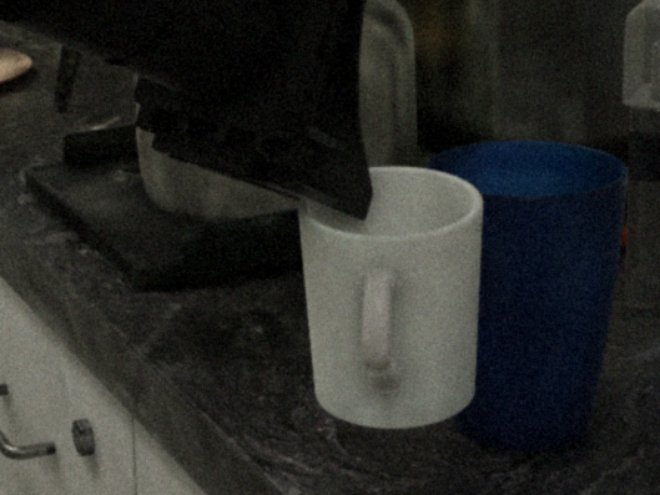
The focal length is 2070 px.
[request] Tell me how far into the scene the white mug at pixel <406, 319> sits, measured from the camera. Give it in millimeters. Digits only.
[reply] 788
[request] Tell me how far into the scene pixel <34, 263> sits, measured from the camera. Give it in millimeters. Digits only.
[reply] 1165
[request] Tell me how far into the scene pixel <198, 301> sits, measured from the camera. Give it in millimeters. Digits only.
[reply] 1077
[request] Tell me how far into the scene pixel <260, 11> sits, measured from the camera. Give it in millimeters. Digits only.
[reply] 734
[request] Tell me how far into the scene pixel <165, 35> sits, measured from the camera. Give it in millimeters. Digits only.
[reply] 707
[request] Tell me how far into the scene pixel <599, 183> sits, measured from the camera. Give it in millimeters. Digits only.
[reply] 904
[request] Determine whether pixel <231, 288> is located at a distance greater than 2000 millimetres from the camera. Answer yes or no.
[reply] no
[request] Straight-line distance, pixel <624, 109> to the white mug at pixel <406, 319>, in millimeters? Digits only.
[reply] 430
